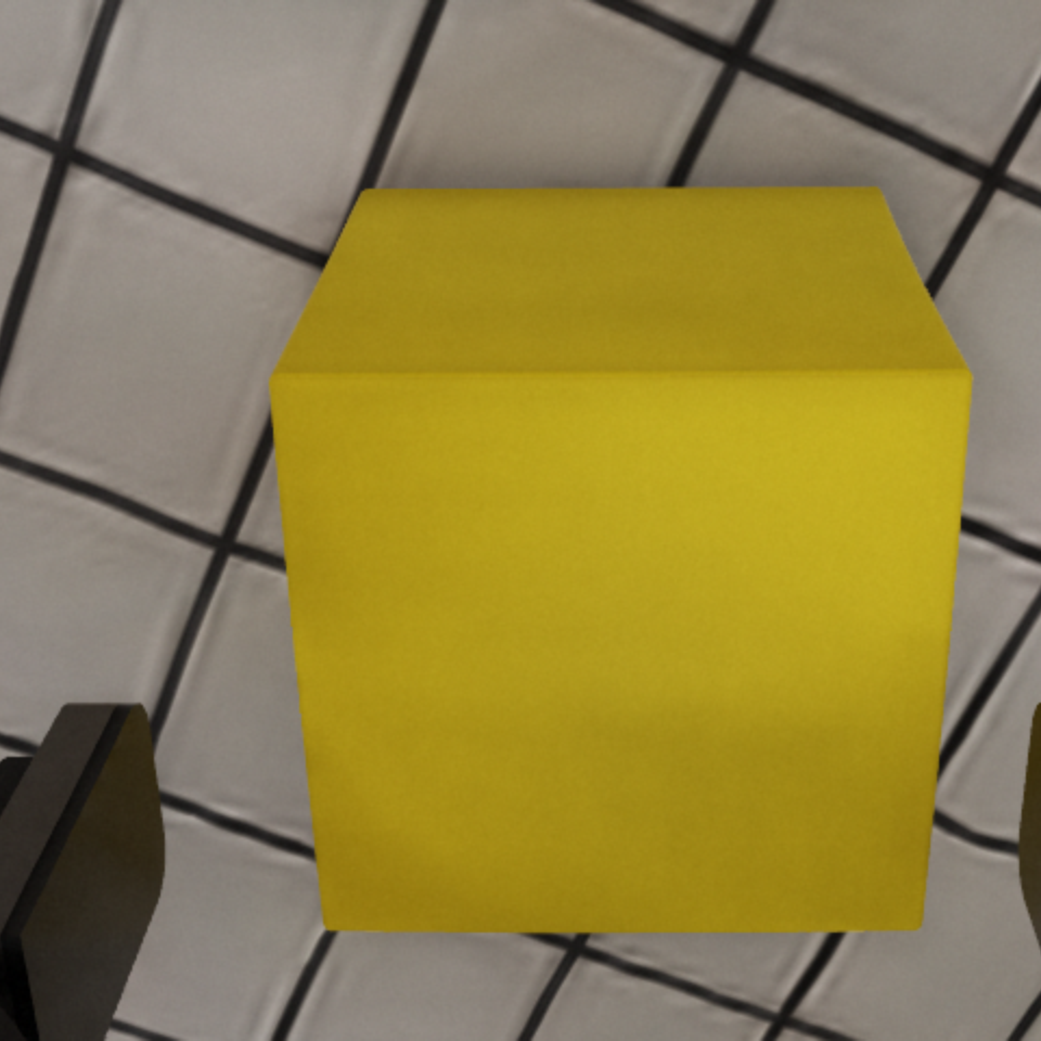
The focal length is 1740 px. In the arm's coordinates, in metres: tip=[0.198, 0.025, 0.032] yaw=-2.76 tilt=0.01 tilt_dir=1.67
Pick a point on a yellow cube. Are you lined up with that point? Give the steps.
Yellow cube: at (497, 400)
Going straight down, the gripper lands at: (595, 679)
Offset right in the image ≈ -0.010 m
Offset up in the image ≈ 0.032 m
Image right, in the arm's axes = (cos(yaw), sin(yaw)) = (cos(-2.76), sin(-2.76)) = (-0.928, -0.372)
Image up, in the arm's axes = (-sin(yaw), cos(yaw)) = (0.372, -0.928)
Move = offset right × image right + offset up × image up = -0.010 × (-0.928, -0.372) + 0.032 × (0.372, -0.928) = (0.021, -0.026) m
Goal = tip + move = (0.198, 0.025) + (0.021, -0.026) = (0.219, -0.001) m
Distance to move = √(0.021² + (-0.026)²) = 0.033 m
Lined up (within 0.02 m)? 0.033 ≥ 0.02, so no
